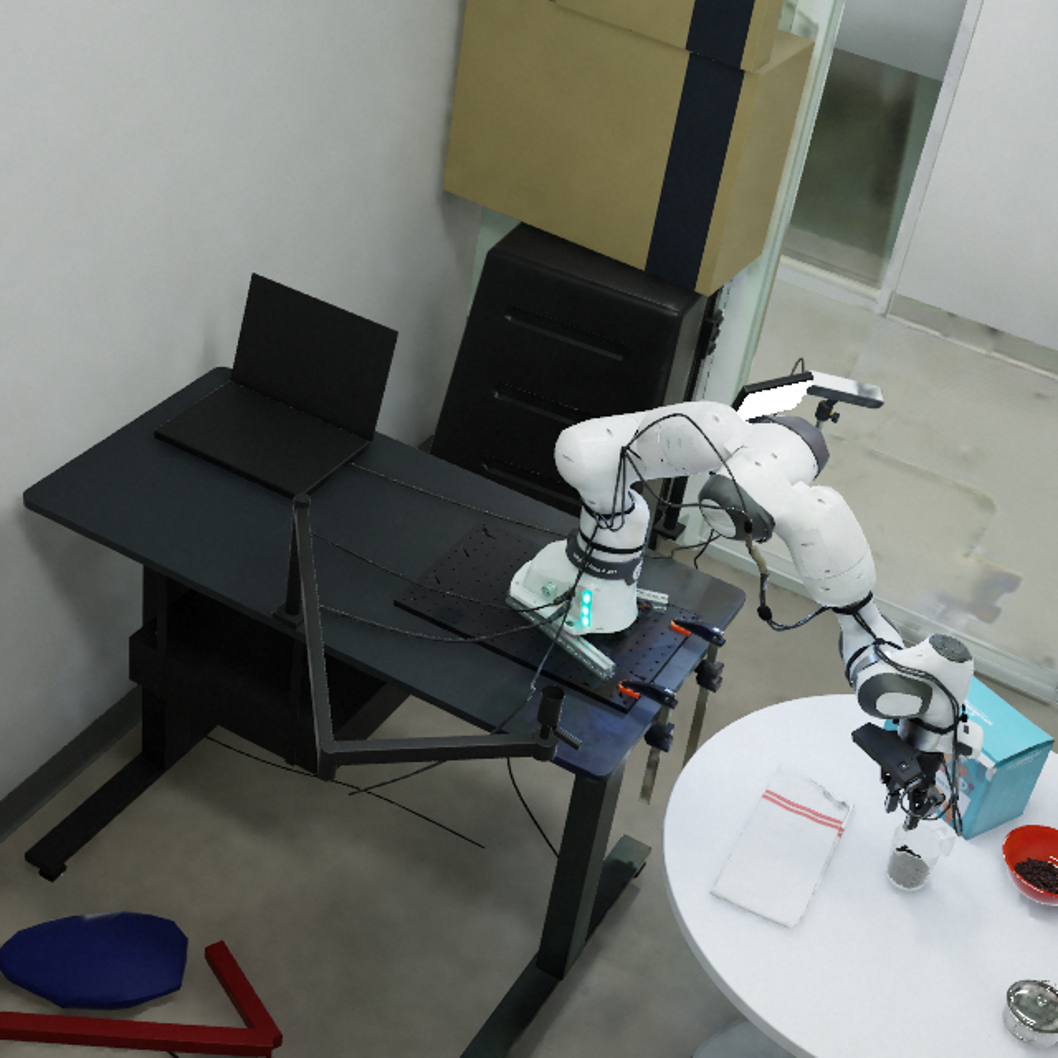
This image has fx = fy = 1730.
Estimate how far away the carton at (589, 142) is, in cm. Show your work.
Real size ≈ 78.9 cm
Opposite edges: (451, 125), (783, 167)
Size in the image = √((783 − 451)² + (167 − 125)²) = 335 px
Distance from the camera = focal length × real size / size in the image = 1730 × 78.9 / 335 = 407.5 cm
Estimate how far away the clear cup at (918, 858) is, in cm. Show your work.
Real size ≈ 10.9 cm
Opposite edges: (910, 890), (927, 825)
Size in the image = √((927 − 910)² + (890 − 825)²) = 67 px
Distance from the camera = focal length × real size / size in the image = 1730 × 10.9 / 67 = 281.4 cm
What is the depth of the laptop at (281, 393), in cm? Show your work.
Real size ≈ 38.8 cm
Opposite edges: (244, 477), (324, 301)
Size in the image = √((324 − 244)² + (477 − 301)²) = 193 px
Distance from the camera = focal length × real size / size in the image = 1730 × 38.8 / 193 = 347.8 cm
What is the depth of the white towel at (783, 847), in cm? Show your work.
Real size ≈ 15.0 cm
Opposite edges: (744, 826), (826, 871)
Size in the image = √((826 − 744)² + (871 − 826)²) = 94 px
Distance from the camera = focal length × real size / size in the image = 1730 × 15.0 / 94 = 276.1 cm
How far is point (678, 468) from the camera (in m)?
2.605
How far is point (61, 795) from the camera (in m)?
3.706
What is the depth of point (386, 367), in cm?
331.8
